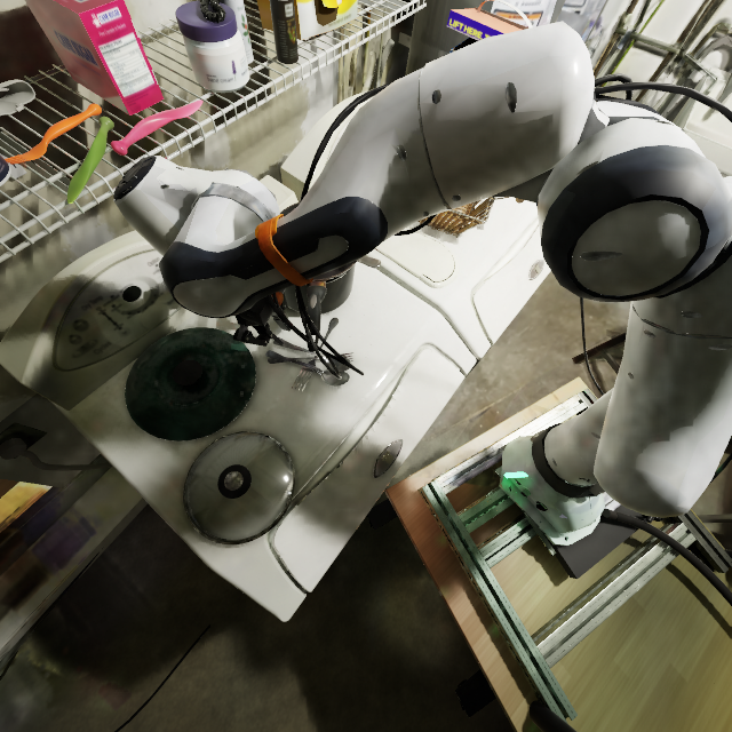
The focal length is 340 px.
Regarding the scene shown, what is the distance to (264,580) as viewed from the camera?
58.7cm

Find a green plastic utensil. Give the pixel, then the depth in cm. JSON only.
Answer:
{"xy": [97, 143], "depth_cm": 49.3}

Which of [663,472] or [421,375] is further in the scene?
[421,375]

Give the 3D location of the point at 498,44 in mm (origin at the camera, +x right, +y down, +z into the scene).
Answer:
(91, -221, 235)

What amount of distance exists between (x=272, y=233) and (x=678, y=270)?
1.000ft

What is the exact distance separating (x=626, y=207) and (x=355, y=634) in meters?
1.543

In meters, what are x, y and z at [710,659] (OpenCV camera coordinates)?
(0.676, 0.575, 0.673)

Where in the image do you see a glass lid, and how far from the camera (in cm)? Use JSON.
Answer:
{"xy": [255, 501], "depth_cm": 57.9}

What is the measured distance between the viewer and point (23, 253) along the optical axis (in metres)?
0.729

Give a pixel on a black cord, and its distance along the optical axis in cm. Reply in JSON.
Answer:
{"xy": [644, 526], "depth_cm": 69.8}

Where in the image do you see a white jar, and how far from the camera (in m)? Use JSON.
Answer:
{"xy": [224, 64], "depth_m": 0.559}

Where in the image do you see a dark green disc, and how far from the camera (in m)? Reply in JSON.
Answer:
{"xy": [212, 382], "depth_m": 0.672}

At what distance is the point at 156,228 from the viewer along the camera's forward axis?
0.403 metres

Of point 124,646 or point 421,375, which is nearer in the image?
point 421,375

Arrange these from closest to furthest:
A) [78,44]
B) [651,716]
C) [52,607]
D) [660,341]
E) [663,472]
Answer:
1. [660,341]
2. [663,472]
3. [78,44]
4. [651,716]
5. [52,607]

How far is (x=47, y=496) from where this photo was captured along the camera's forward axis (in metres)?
1.217

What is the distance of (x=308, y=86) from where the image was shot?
1.117 m

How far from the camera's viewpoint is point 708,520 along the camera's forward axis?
1433 millimetres

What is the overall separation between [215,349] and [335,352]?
15.39 inches

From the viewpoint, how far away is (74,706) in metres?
1.130

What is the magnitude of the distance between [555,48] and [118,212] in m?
0.973

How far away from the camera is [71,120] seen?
513mm

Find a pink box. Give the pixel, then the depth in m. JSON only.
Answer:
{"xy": [111, 71], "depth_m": 0.499}
